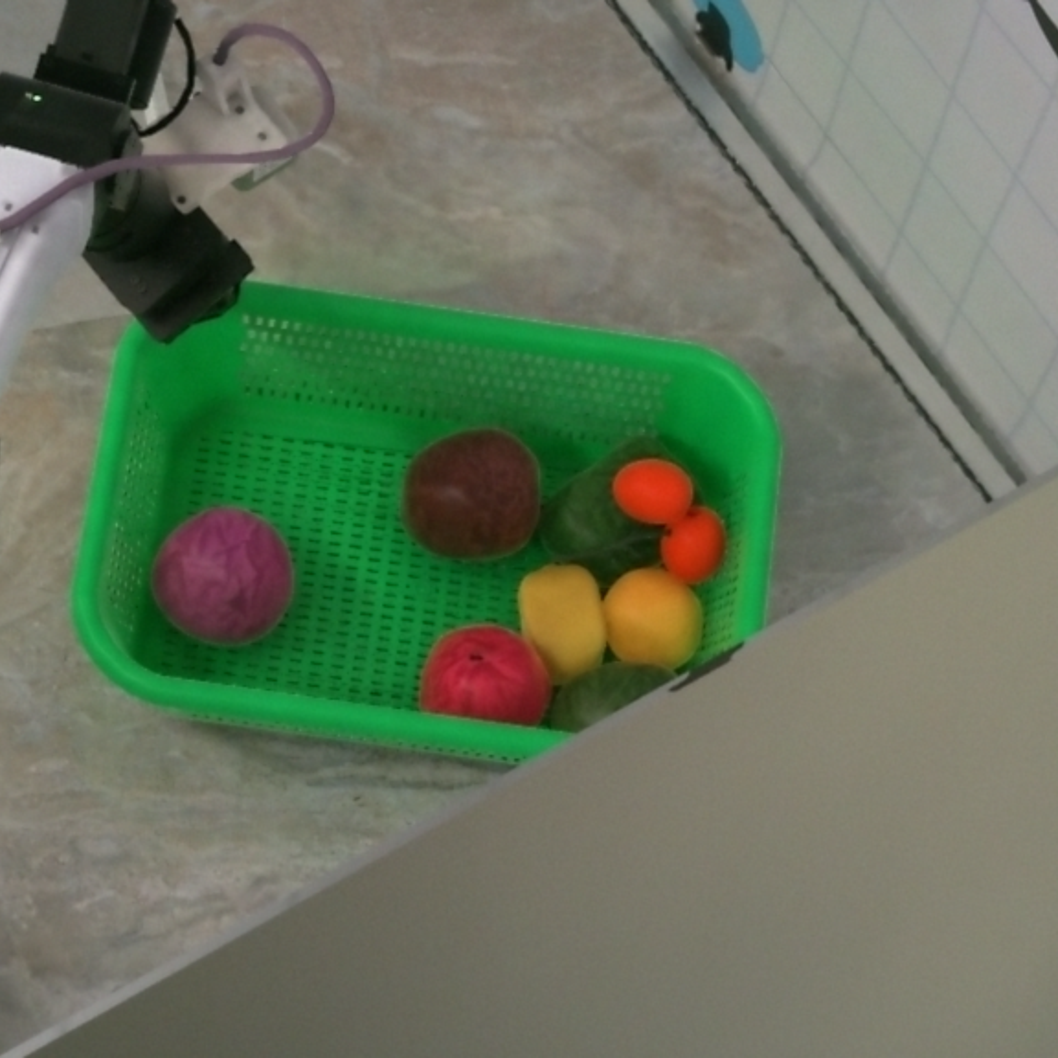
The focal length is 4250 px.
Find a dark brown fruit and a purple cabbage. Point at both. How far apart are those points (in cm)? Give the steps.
Dark brown fruit: at (478, 485), depth ≈ 236.8 cm
Purple cabbage: at (243, 561), depth ≈ 233.6 cm
Difference across the image ≈ 13.5 cm
Depth difference = 236.8 - 233.6 = 3.2 cm
Straight-line distance = √(difference across the image² + depth difference²) = √(13.5² + 3.2²) = 13.9 cm
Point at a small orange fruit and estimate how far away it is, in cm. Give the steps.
Position in the image: (640, 608)
Edges: (604, 619), (701, 619)
Size in the image = 701 - 604 = 97 px
Actual size ≈ 5.4 cm
Distance from the camera = focal length · actual size / size in the image = 4250 · 5.4 / 97 = 236.6 cm
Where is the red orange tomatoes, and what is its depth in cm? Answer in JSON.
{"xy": [686, 528], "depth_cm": 237.1}
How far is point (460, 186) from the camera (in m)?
2.55
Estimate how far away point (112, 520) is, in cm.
232.3
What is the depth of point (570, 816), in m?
1.43
